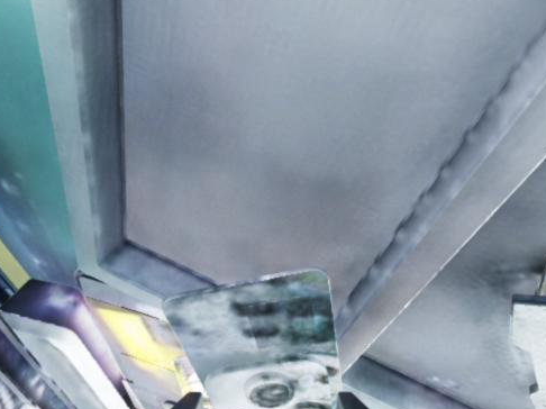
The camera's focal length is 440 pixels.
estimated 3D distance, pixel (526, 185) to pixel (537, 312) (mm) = 38
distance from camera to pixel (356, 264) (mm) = 147
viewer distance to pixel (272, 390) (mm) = 117
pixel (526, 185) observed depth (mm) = 108
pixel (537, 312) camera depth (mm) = 120
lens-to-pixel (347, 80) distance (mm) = 108
